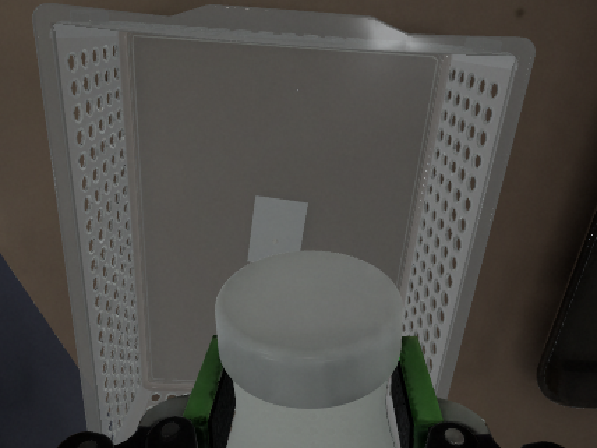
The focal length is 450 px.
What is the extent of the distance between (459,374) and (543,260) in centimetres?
11.4

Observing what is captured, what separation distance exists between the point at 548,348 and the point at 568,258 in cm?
6.4

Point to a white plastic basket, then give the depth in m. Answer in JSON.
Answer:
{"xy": [361, 119], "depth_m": 0.271}

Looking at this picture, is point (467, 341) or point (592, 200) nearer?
point (592, 200)

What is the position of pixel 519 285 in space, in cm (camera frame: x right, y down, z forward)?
(16.1, 4.3, 33.3)

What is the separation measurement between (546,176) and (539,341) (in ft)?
0.453

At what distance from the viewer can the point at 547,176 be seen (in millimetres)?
295

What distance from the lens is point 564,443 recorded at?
409 mm

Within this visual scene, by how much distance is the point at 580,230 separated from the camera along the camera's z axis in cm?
31.4

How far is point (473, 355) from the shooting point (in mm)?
362

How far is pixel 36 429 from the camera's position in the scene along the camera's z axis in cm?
165.2

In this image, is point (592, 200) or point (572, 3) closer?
point (572, 3)

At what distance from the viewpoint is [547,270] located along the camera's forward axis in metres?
0.328

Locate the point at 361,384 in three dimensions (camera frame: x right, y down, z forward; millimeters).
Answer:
(15, 38, 113)

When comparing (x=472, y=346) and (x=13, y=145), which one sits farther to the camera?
(x=472, y=346)

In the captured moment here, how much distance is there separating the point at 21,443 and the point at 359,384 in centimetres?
200.7

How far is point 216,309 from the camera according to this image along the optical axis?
0.410 ft

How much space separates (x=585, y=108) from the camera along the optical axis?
0.275 meters
